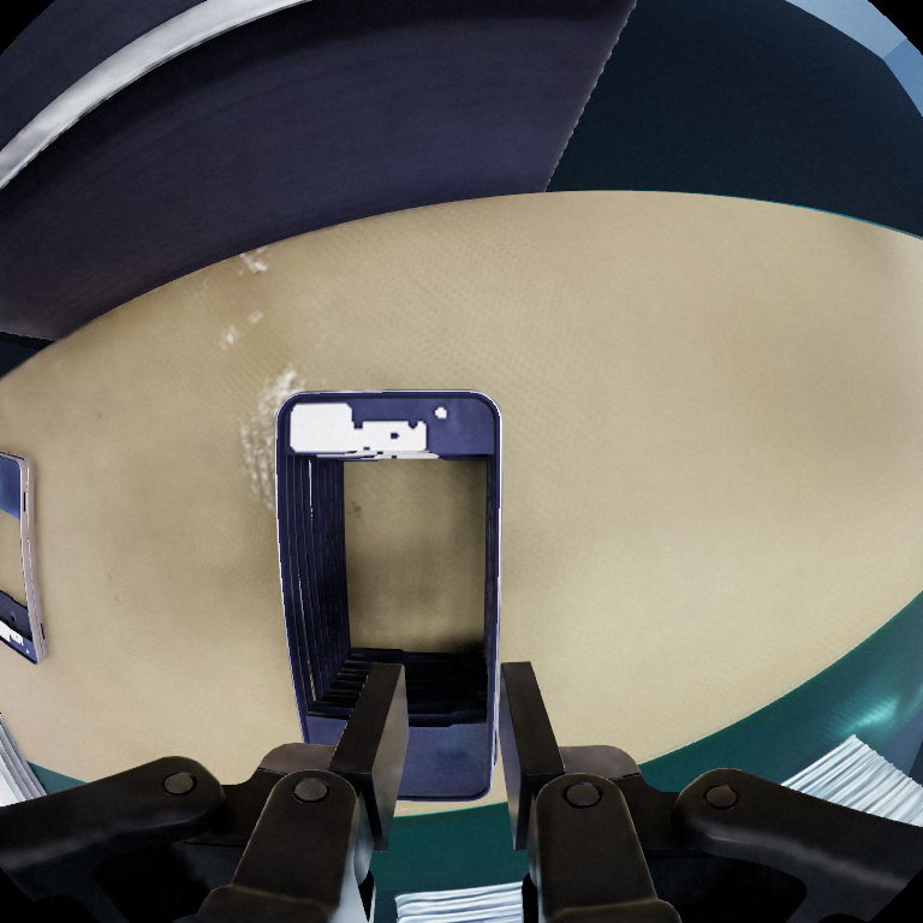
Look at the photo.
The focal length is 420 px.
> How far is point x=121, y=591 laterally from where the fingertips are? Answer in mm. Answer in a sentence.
The left/right gap between the gripper fingers and point x=121, y=591 measures 216 mm left.
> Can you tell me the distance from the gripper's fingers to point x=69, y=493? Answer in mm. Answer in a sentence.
Point x=69, y=493 lies roughly 288 mm from the fingertips.
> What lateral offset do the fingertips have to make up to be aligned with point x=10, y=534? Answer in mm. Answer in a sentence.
To be in line with point x=10, y=534, the fingertips should slide 359 mm left.
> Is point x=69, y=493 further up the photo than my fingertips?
Yes.
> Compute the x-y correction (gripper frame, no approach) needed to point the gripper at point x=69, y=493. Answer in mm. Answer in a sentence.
Aligning the claw with point x=69, y=493 in the gripper frame takes 263 mm left and 33 mm up.
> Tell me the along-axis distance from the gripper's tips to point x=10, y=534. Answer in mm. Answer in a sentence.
Along where the gripper points, the separation between its tips and point x=10, y=534 is 110 mm.
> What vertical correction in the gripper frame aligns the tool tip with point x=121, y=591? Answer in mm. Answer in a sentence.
The up/down move of the end effector in its own frame that lines it up with point x=121, y=591 is 29 mm down.
